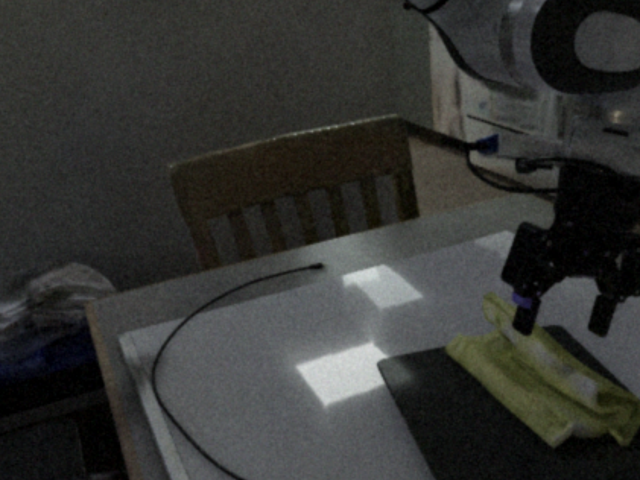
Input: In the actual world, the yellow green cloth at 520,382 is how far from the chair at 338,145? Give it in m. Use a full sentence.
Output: The yellow green cloth at 520,382 and the chair at 338,145 sit about 0.70 metres from each other.
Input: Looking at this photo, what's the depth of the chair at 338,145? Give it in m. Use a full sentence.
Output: As far as I can tell, the chair at 338,145 is 1.37 metres from the camera.
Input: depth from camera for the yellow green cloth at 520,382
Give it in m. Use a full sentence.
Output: The z-distance from the camera to the yellow green cloth at 520,382 is 0.76 metres.
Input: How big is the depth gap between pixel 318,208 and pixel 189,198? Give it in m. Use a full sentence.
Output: Pixel 318,208 is farther from the camera than pixel 189,198 by 0.92 metres.
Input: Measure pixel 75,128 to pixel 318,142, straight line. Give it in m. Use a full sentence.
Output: The segment joining pixel 75,128 and pixel 318,142 has a length of 0.79 metres.
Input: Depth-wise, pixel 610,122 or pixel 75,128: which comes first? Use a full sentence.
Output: Of pixel 75,128 and pixel 610,122, the one nearer the lens is pixel 610,122.
